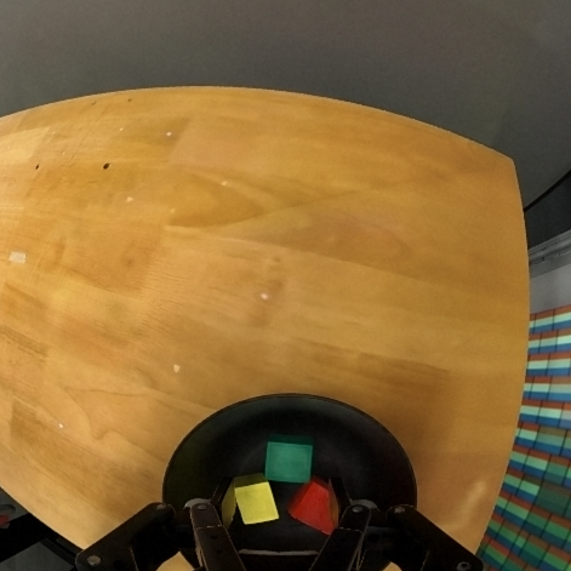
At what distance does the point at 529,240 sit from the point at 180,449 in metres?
1.571

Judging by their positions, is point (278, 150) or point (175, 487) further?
point (278, 150)

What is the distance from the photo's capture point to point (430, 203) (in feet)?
0.929

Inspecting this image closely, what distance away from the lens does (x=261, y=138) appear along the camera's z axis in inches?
12.11

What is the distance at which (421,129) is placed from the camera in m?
0.315

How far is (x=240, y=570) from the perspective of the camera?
62mm

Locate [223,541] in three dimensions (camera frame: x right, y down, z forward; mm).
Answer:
(-23, 92, 77)

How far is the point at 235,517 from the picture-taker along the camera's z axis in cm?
19.5

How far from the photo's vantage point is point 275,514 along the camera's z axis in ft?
0.579

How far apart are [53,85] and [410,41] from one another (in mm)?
614

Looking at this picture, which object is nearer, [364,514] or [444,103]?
[364,514]

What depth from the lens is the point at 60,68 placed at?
12.70 inches

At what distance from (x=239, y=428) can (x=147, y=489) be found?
0.387 feet

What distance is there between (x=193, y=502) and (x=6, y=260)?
394 mm

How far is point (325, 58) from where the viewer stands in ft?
1.032

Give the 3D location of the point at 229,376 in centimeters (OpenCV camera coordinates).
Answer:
(-4.7, 7.6, 23.7)
